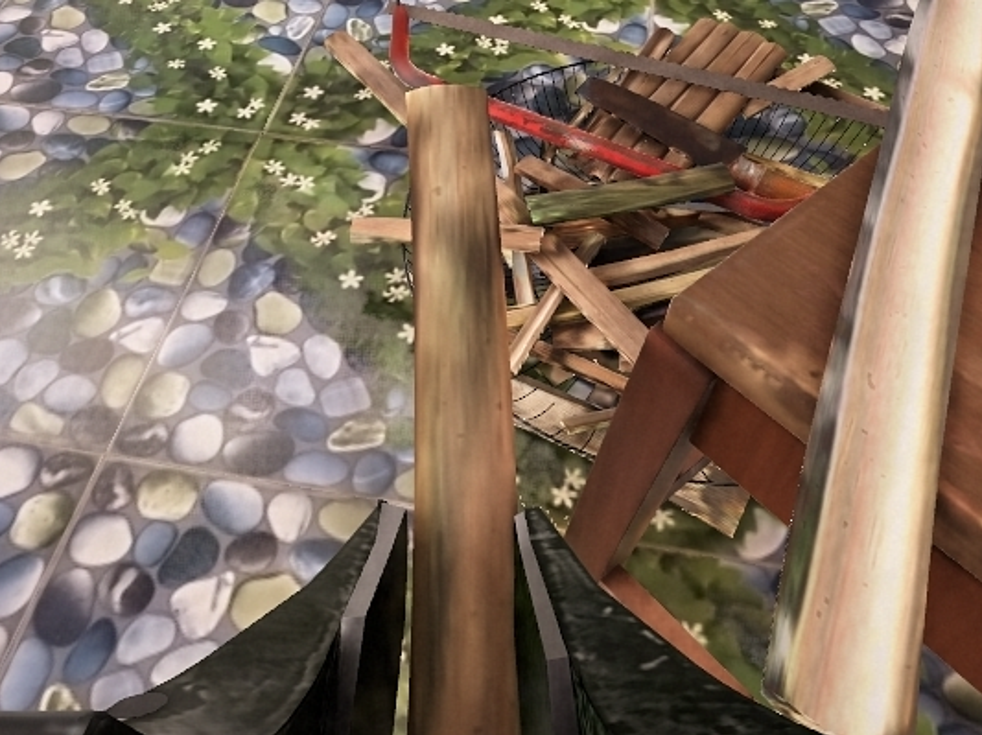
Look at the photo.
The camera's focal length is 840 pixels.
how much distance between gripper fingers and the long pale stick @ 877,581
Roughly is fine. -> I estimate 15 cm.
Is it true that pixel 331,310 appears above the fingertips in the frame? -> Yes.
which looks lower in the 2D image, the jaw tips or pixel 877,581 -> In the 2D image, pixel 877,581 appears lower than the jaw tips.
